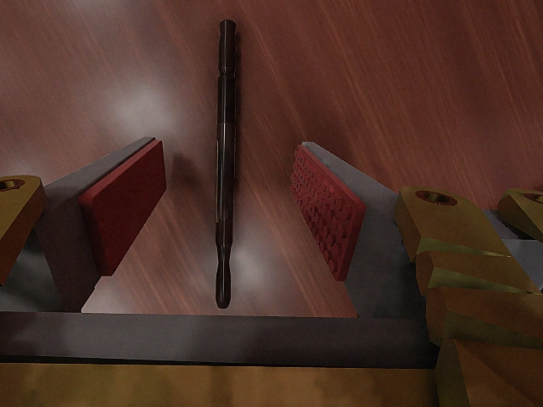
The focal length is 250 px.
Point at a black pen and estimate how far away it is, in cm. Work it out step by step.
Position in the image: (223, 188)
Opposite edges: (221, 309), (227, 19)
Apparent size = √((227 - 221)² + (309 - 19)²) = 290 px
Real size ≈ 13.3 cm
Depth = focal length × real size / apparent size = 250 × 13.3 / 290 = 11.5 cm
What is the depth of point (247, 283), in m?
0.131
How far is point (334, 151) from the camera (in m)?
0.124
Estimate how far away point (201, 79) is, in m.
0.120
